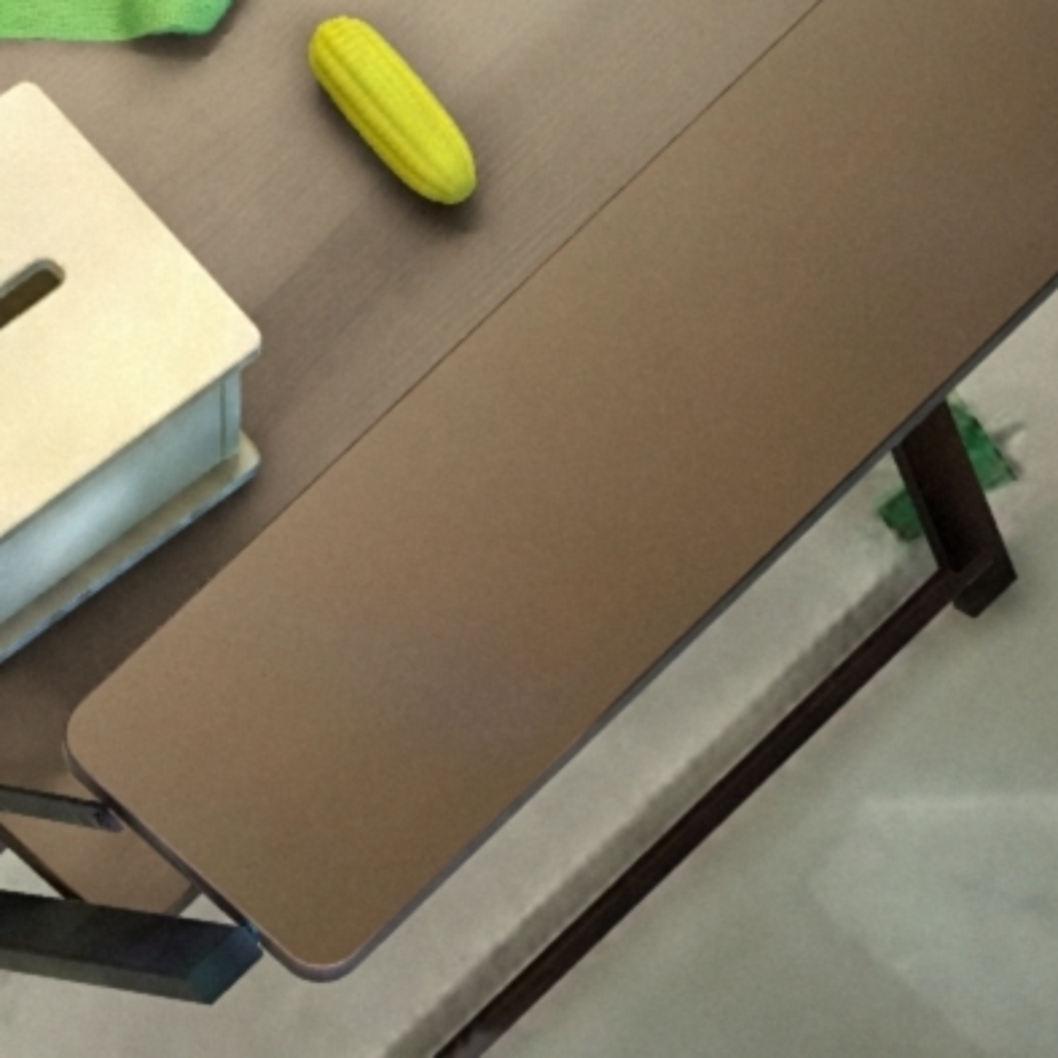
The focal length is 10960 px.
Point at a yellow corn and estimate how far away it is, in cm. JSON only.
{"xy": [374, 100], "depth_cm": 439.6}
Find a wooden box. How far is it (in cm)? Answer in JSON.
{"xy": [41, 382], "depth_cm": 425.2}
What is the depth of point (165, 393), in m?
4.249
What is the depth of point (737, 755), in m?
5.053
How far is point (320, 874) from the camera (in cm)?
414.1
